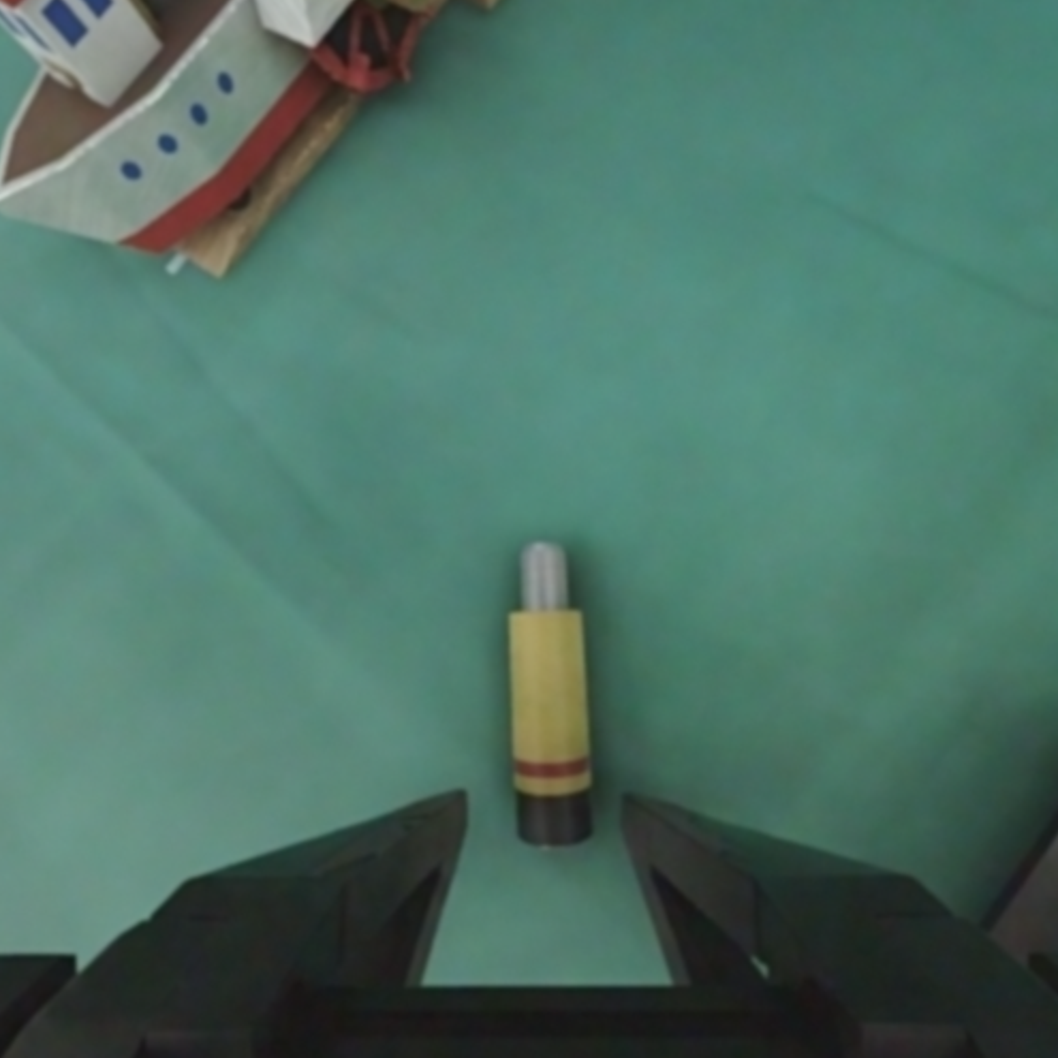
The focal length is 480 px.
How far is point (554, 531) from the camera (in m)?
0.166
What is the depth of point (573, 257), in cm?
18.6
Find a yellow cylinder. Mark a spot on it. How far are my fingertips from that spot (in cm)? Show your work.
Where the fingertips would meet: at (544, 798), depth ~ 13.9 cm
Yellow cylinder: at (558, 727), depth ~ 13.3 cm
Forward = object depth - fingertip depth = 13.3 - 13.9 = -0.6 cm
Right of the fingertips ~ 0.4 cm
Down from the fingertips ~ -2.3 cm
Distance = sqrt(forward**2 + right**2 + down**2) = sqrt((-0.6)**2 + 0.4**2 + (-2.3)**2) = 2.4 cm
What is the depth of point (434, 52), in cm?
21.6
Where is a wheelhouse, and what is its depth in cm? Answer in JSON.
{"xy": [67, 18], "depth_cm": 14.2}
